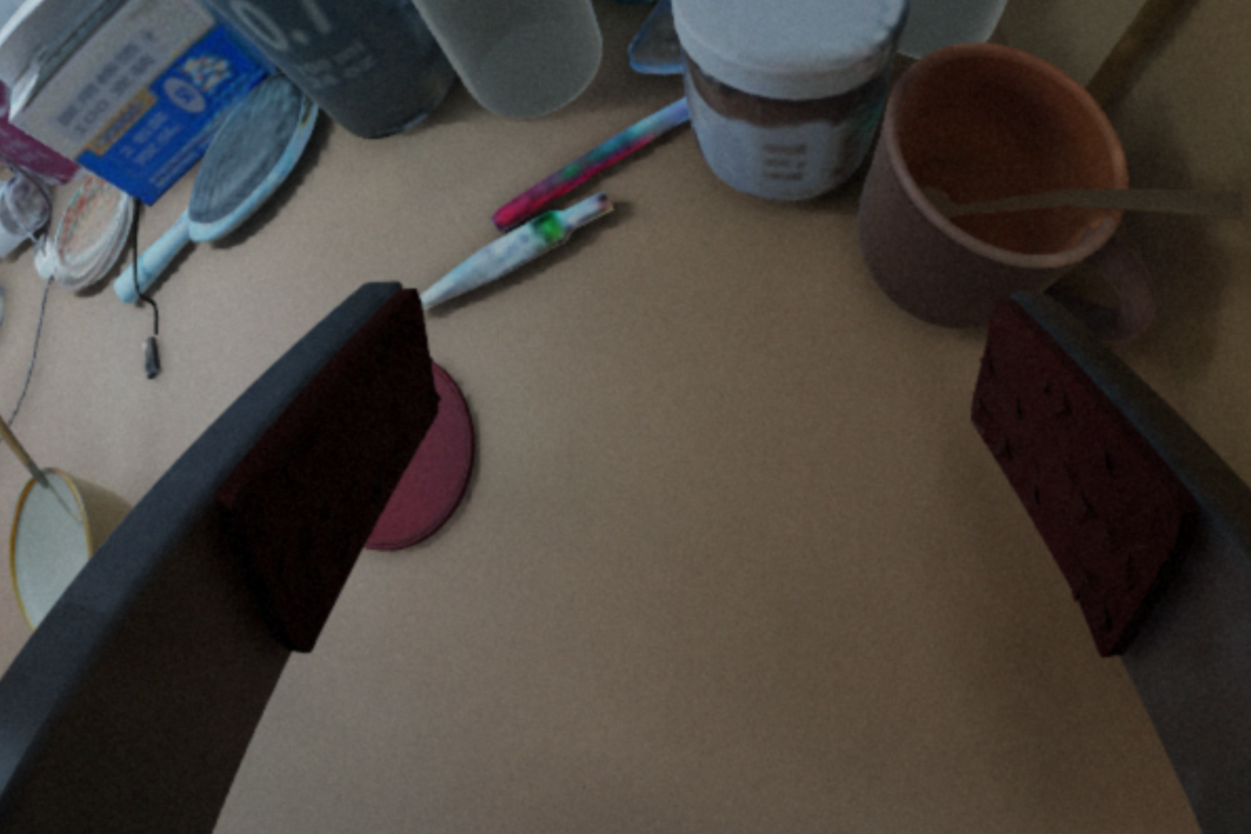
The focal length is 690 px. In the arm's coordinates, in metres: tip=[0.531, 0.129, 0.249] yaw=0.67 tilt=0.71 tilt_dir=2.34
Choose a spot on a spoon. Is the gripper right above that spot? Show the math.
Spoon: at (1201, 203)
Where the gripper would land: (738, 477)
Error right in the picture: about 0.149 m
Error up in the picture: about 0.077 m
Picture right, in the arm's axes = (cos(yaw), sin(yaw)) = (cos(0.67), sin(0.67)) = (0.784, 0.621)
Picture up, in the arm's axes = (-sin(yaw), cos(yaw)) = (-0.621, 0.784)
Move = error right * picture right + error up * picture up = 0.149 * (0.784, 0.621) + 0.077 * (-0.621, 0.784) = (0.069, 0.153) m
Target = tip + move = (0.531, 0.129) + (0.069, 0.153) = (0.600, 0.282) m
Distance to move = sqrt(0.069^2 + 0.153^2) = 0.168 m
Lined up (within 0.02 m)? 0.168 >= 0.02, so no
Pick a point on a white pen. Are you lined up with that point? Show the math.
White pen: at (502, 249)
Where the gripper would land: (738, 477)
Error right in the picture: about -0.105 m
Error up in the picture: about 0.097 m
Picture right, in the arm's axes = (cos(yaw), sin(yaw)) = (cos(0.67), sin(0.67)) = (0.784, 0.621)
Picture up, in the arm's axes = (-sin(yaw), cos(yaw)) = (-0.621, 0.784)
Move = error right * picture right + error up * picture up = -0.105 * (0.784, 0.621) + 0.097 * (-0.621, 0.784) = (-0.143, 0.011) m
Target = tip + move = (0.531, 0.129) + (-0.143, 0.011) = (0.388, 0.140) m
Distance to move = sqrt((-0.143)^2 + 0.011^2) = 0.143 m
Lined up (within 0.02 m)? 0.143 >= 0.02, so no
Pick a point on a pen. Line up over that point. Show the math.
Pen: at (523, 205)
Where the gripper would land: (738, 477)
Error right in the picture: about -0.100 m
Error up in the picture: about 0.122 m
Picture right, in the arm's axes = (cos(yaw), sin(yaw)) = (cos(0.67), sin(0.67)) = (0.784, 0.621)
Picture up, in the arm's axes = (-sin(yaw), cos(yaw)) = (-0.621, 0.784)
Move = error right * picture right + error up * picture up = -0.100 * (0.784, 0.621) + 0.122 * (-0.621, 0.784) = (-0.154, 0.034) m
Target = tip + move = (0.531, 0.129) + (-0.154, 0.034) = (0.377, 0.163) m
Distance to move = sqrt((-0.154)^2 + 0.034^2) = 0.158 m
Already lined up (within 0.02 m)? 0.158 >= 0.02, so no
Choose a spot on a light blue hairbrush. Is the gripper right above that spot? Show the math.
Light blue hairbrush: at (230, 182)
Where the gripper would land: (738, 477)
Error right in the picture: about -0.273 m
Error up in the picture: about 0.148 m
Picture right, in the arm's axes = (cos(yaw), sin(yaw)) = (cos(0.67), sin(0.67)) = (0.784, 0.621)
Picture up, in the arm's axes = (-sin(yaw), cos(yaw)) = (-0.621, 0.784)
Move = error right * picture right + error up * picture up = -0.273 * (0.784, 0.621) + 0.148 * (-0.621, 0.784) = (-0.306, -0.054) m
Target = tip + move = (0.531, 0.129) + (-0.306, -0.054) = (0.225, 0.075) m
Distance to move = sqrt((-0.306)^2 + (-0.054)^2) = 0.311 m
Lined up (within 0.02 m)? 0.311 >= 0.02, so no
